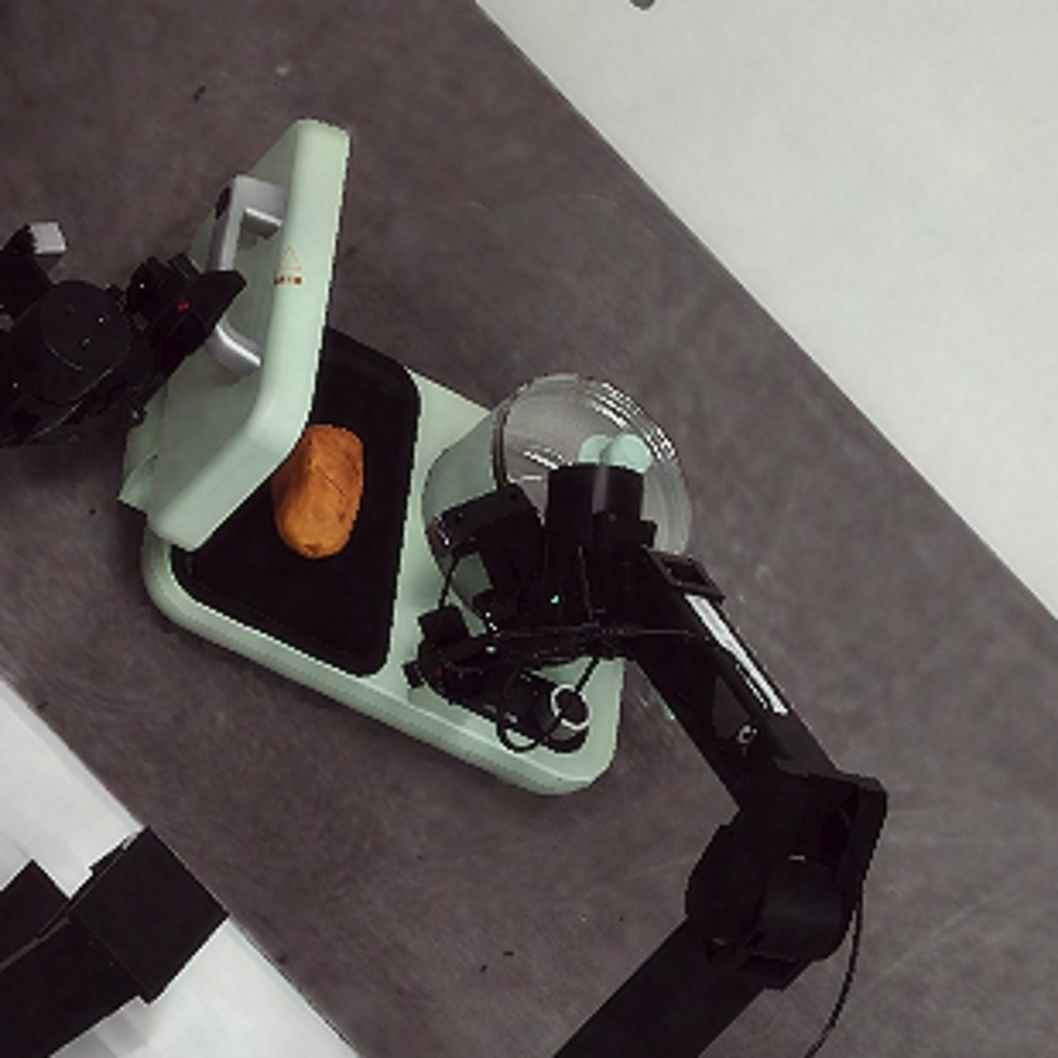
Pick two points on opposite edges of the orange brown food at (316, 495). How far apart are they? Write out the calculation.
True span ~ 8.8 cm
Endpoints: (316, 425), (316, 557)
Span in pixels = 557 - 425 = 132 px
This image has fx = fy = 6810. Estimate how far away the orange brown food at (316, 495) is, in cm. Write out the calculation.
Distance from the camera = focal length * true span / span in pixels = 6810 * 8.8 / 132 = 454.0 cm
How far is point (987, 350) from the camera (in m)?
4.857
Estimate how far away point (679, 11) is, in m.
4.799
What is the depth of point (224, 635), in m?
4.389
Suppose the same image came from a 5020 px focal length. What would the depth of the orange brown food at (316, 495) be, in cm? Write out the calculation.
Distance from the camera = focal length * true span / span in pixels = 5020 * 8.8 / 132 = 334.7 cm
